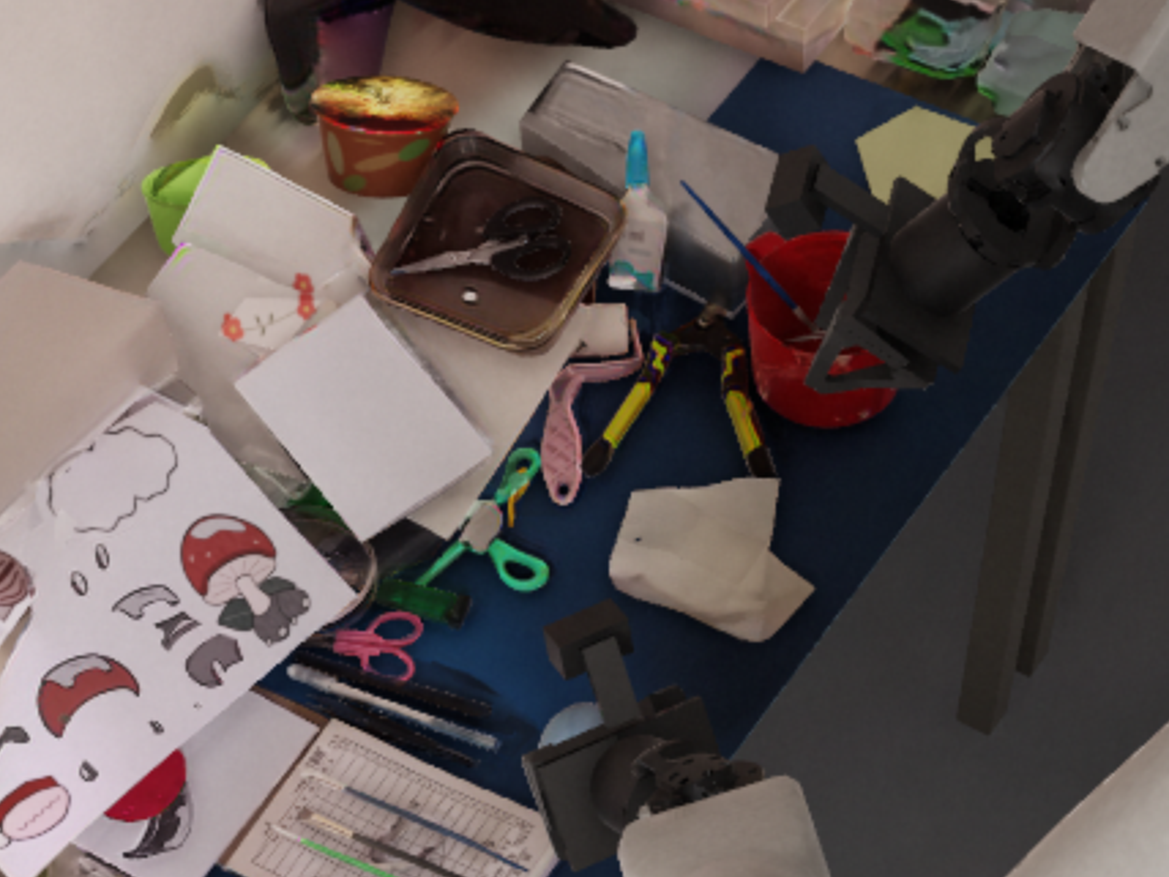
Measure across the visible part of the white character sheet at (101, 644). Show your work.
Physical span ≈ 15.8 cm
Endpoints: (22, 553), (185, 740)
Span in the image = √((185 − 22)² + (740 − 553)²) = 248 px
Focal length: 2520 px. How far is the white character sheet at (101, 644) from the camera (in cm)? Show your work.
Depth = focal length × physical span ÷ span in the image = 2520 × 15.8 ÷ 248 = 160.5 cm
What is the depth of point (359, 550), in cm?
166.9
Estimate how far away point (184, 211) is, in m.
1.785
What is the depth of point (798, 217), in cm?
136.1
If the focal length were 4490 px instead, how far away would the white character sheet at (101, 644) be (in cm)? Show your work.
Depth = focal length × physical span ÷ span in the image = 4490 × 15.8 ÷ 248 = 286.1 cm
